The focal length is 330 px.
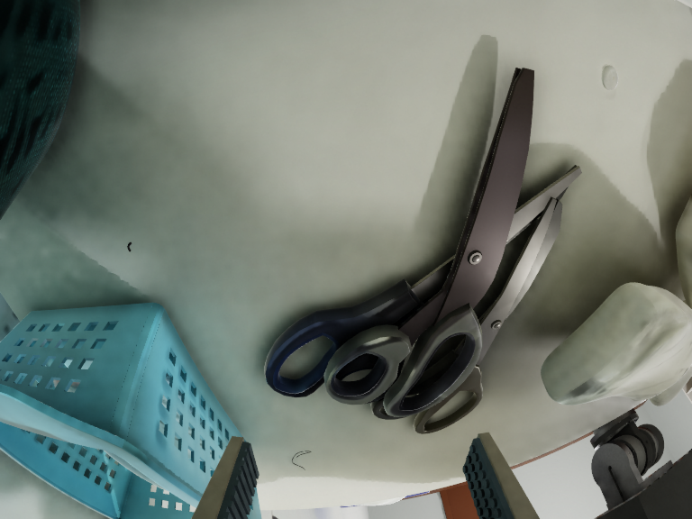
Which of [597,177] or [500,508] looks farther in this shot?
[597,177]

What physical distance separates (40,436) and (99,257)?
17.7 centimetres

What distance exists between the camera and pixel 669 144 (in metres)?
0.121

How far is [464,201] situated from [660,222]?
173mm

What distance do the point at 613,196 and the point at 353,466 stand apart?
0.320 m

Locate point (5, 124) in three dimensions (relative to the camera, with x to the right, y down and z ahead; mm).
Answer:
(-88, -35, 46)

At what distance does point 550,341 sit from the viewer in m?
0.203

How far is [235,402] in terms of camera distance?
0.660ft

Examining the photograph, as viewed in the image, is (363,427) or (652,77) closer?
(652,77)

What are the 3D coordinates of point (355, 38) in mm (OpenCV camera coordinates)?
(3, -76, 94)

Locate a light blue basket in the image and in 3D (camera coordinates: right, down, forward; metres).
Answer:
[119,404], at (-0.082, 0.052, 0.089)

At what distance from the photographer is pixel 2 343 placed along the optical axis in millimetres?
112

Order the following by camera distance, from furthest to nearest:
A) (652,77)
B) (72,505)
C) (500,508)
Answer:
(72,505) → (652,77) → (500,508)

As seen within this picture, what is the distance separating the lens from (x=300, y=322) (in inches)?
6.17

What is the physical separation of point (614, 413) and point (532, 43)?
0.575 m

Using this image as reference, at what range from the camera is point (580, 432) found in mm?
371

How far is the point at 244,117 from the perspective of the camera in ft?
0.349

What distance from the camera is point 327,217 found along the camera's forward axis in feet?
0.434
